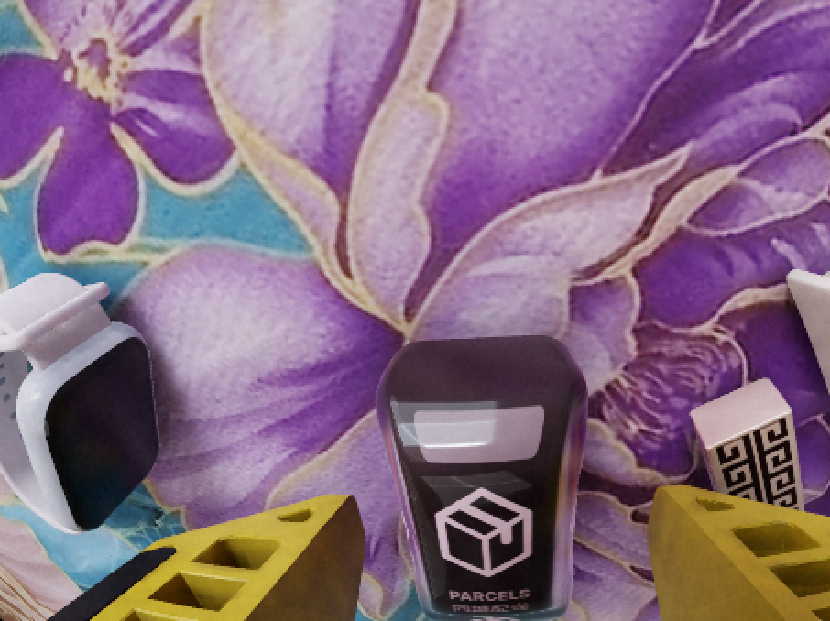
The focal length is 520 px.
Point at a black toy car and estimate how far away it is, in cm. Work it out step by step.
Location: (488, 563)
Endpoints: (393, 479), (578, 479)
Size in pixels = 578 - 393 = 185 px
Actual size ≈ 3.0 cm
Depth = focal length × actual size / size in pixels = 520 × 3.0 / 185 = 8.4 cm
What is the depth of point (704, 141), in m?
0.07
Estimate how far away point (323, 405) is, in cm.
9.9
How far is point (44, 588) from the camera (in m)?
0.15
